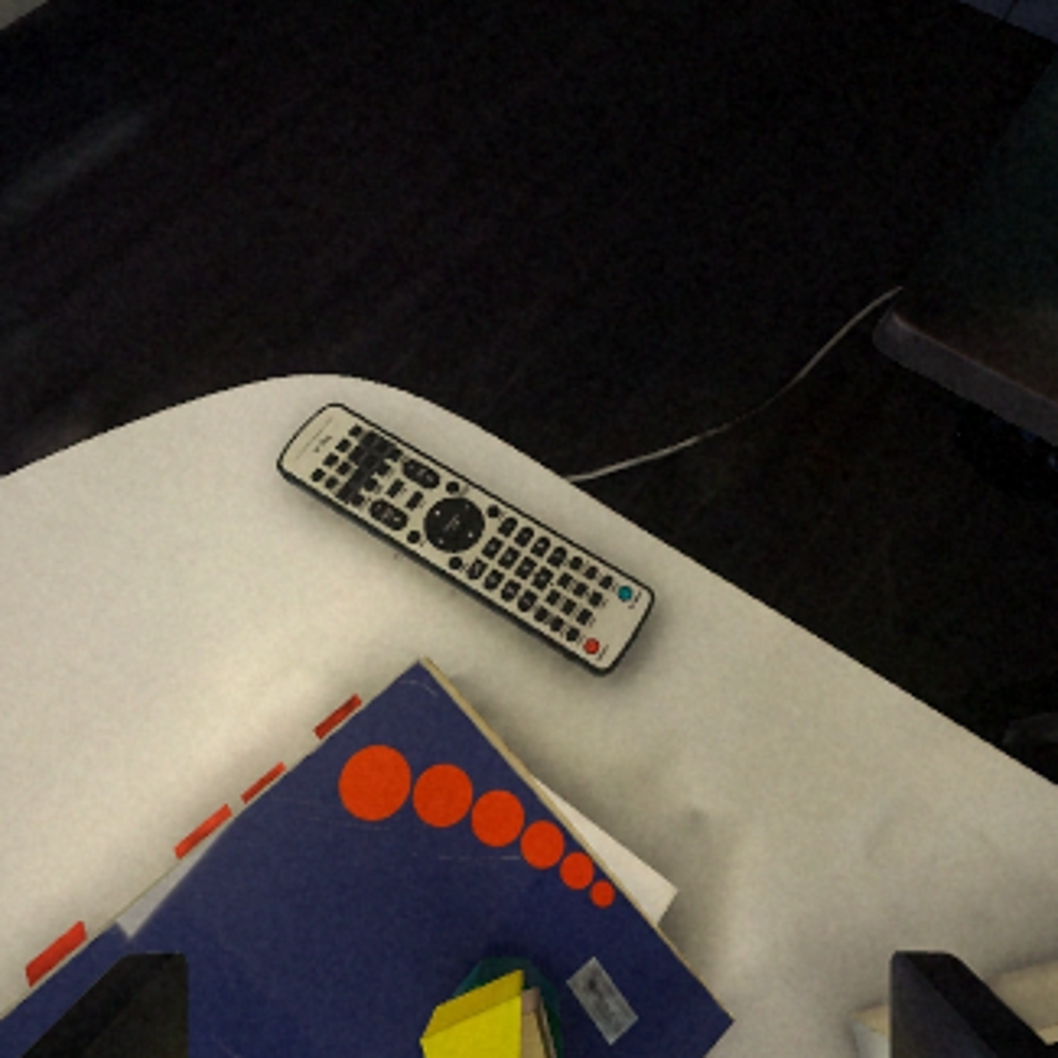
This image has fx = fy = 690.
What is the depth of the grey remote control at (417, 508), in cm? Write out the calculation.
True size ≈ 20.5 cm
Opposite edges: (293, 434), (634, 639)
Size in pixels = √((634 - 293)² + (639 - 434)²) = 398 px
Depth = focal length · true size / size in pixels = 690 · 20.5 / 398 = 35.5 cm
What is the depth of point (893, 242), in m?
1.427
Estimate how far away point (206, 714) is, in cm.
33.3
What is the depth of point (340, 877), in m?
0.268
